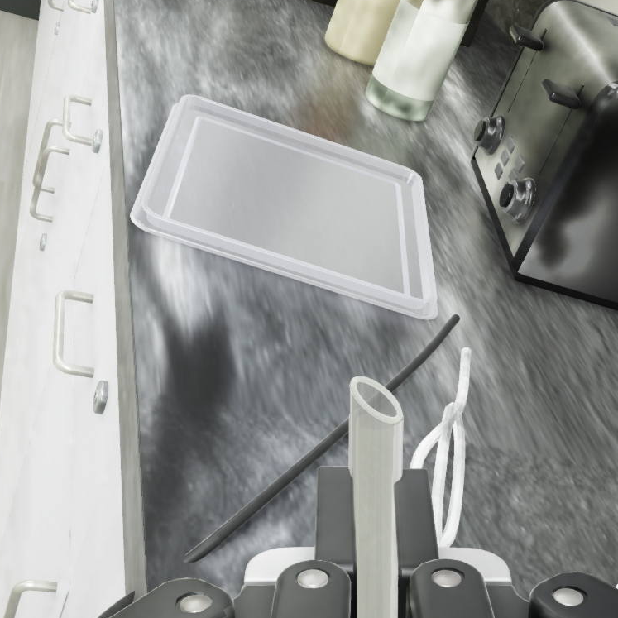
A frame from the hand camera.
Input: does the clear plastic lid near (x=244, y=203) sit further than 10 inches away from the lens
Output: yes
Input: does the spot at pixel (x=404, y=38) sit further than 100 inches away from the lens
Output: no
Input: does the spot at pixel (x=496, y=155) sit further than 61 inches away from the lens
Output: no
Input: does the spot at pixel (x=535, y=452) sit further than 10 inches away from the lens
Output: yes
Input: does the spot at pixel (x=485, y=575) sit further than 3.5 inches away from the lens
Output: yes
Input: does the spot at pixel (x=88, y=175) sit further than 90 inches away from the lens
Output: no
